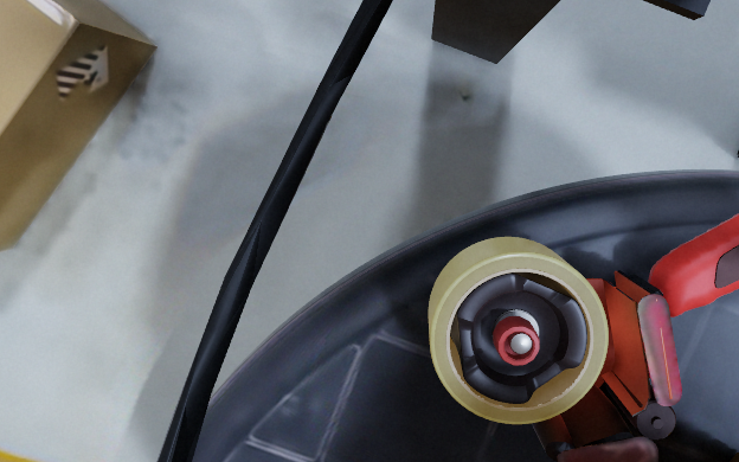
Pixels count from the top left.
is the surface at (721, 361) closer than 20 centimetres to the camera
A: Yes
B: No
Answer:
B: No
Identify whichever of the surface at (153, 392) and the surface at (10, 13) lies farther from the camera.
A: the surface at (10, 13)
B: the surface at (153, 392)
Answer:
B: the surface at (153, 392)
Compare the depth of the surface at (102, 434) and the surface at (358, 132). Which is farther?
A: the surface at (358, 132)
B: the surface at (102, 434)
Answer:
B: the surface at (102, 434)
